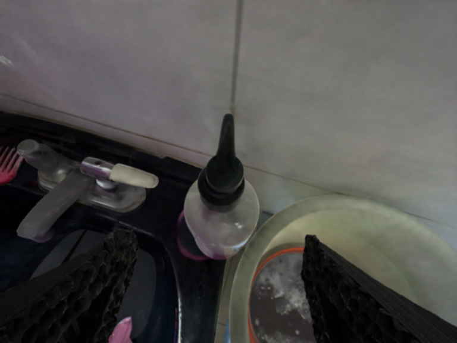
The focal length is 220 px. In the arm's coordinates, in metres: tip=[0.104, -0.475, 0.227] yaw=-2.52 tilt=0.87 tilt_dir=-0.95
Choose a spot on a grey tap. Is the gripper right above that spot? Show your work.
Grey tap: at (56, 169)
Going straight down, the gripper lands at: (220, 257)
Gap right in the image ≈ -0.222 m
Gap up in the image ≈ 0.102 m
Image right, in the arm's axes = (cos(yaw), sin(yaw)) = (cos(-2.52), sin(-2.52)) = (-0.813, -0.582)
Image up, in the arm's axes = (-sin(yaw), cos(yaw)) = (0.582, -0.813)
Move = gap right × image right + gap up × image up = -0.222 × (-0.813, -0.582) + 0.102 × (0.582, -0.813) = (0.240, 0.046) m
Target = tip + move = (0.104, -0.475) + (0.240, 0.046) = (0.344, -0.429) m
Distance to move = √(0.240² + 0.046²) = 0.244 m
Lined up (within 0.02 m)? 0.244 ≥ 0.02, so no
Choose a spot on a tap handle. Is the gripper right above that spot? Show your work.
Tap handle: at (109, 170)
Going straight down, the gripper lands at: (220, 257)
Gap right in the image ≈ -0.121 m
Gap up in the image ≈ 0.080 m
Image right, in the arm's axes = (cos(yaw), sin(yaw)) = (cos(-2.52), sin(-2.52)) = (-0.813, -0.582)
Image up, in the arm's axes = (-sin(yaw), cos(yaw)) = (0.582, -0.813)
Move = gap right × image right + gap up × image up = -0.121 × (-0.813, -0.582) + 0.080 × (0.582, -0.813) = (0.145, 0.005) m
Target = tip + move = (0.104, -0.475) + (0.145, 0.005) = (0.249, -0.470) m
Distance to move = √(0.145² + 0.005²) = 0.145 m
Lined up (within 0.02 m)? 0.145 ≥ 0.02, so no
